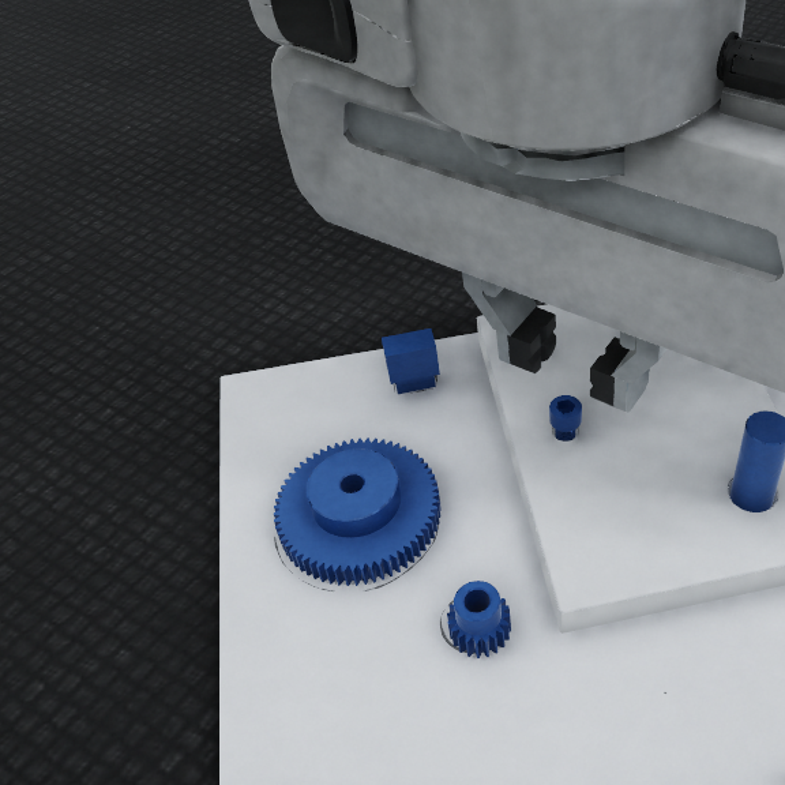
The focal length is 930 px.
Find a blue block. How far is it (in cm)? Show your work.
Location: (420, 356)
Edges: (387, 366), (437, 356)
Size in pixels = sqrt((437 - 387)^2 + (366 - 356)^2) = 51 px
True size: about 2.1 cm
Distance from the camera = focal length * true size / size in pixels = 930 * 2.1 / 51 = 38.3 cm
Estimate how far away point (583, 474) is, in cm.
34.2
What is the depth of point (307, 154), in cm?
30.4
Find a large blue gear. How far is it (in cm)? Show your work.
Location: (363, 498)
Edges: (275, 525), (440, 498)
Size in pixels = sqrt((440 - 275)^2 + (525 - 498)^2) = 167 px
True size: about 6.0 cm
Distance from the camera = focal length * true size / size in pixels = 930 * 6.0 / 167 = 33.4 cm
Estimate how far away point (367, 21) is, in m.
0.232
